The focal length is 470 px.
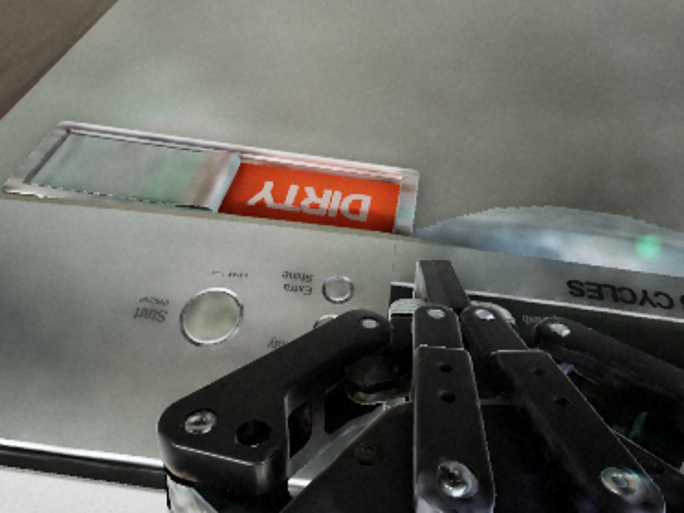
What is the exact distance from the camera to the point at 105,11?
1.095 ft

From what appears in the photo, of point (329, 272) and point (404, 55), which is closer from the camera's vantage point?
point (329, 272)

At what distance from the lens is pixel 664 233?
21.0 cm

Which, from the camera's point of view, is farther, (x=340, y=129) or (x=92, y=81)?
(x=92, y=81)

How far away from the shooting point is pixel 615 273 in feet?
0.577

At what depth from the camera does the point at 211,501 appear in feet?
0.257

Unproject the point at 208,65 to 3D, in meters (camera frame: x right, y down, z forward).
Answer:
(-0.079, -0.114, 0.288)

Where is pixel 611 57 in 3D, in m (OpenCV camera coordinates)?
(0.182, -0.134, 0.306)

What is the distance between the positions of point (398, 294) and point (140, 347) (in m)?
0.092

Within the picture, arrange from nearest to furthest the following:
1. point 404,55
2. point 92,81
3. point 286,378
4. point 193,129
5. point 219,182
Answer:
point 286,378, point 219,182, point 193,129, point 92,81, point 404,55

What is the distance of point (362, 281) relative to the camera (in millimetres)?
174

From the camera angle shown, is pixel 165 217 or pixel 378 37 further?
pixel 378 37

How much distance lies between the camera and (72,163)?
22.3 cm

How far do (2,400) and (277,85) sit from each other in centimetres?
20.0

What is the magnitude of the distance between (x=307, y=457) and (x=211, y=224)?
0.368 feet

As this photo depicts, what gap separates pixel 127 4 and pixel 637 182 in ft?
1.120

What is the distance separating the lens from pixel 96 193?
0.211 metres

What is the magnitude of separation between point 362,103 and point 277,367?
7.95 inches

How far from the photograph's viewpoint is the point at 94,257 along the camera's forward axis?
0.184 metres

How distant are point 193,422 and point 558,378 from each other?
69 millimetres

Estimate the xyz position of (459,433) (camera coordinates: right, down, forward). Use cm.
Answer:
(1.9, 2.9, 7.6)

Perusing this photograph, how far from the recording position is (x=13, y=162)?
234mm

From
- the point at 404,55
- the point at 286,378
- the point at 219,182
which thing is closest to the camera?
the point at 286,378
